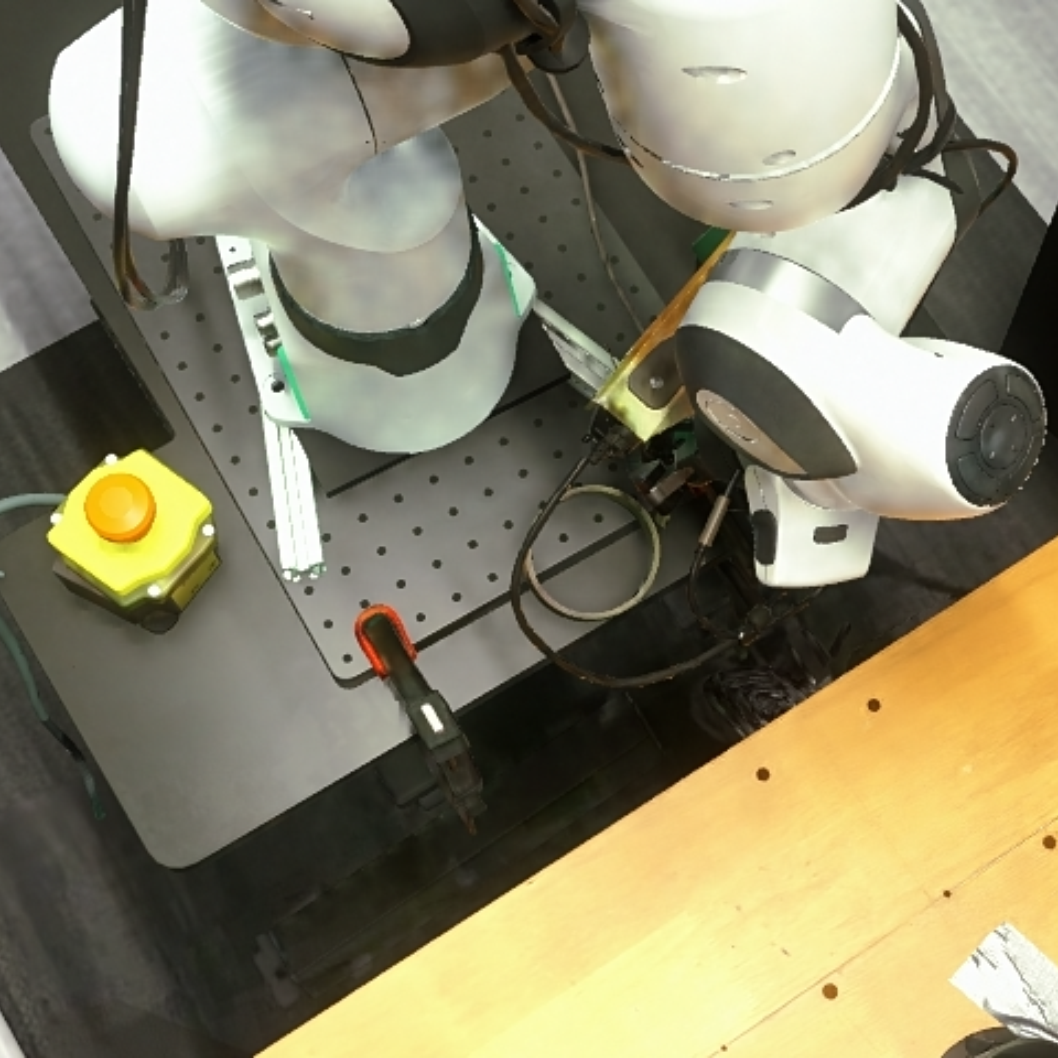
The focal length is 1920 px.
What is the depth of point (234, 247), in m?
1.226
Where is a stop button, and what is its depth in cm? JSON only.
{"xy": [135, 556], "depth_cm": 114.0}
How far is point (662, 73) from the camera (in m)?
0.628
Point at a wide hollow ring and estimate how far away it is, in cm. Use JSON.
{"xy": [642, 589], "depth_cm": 117.7}
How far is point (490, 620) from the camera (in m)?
1.195
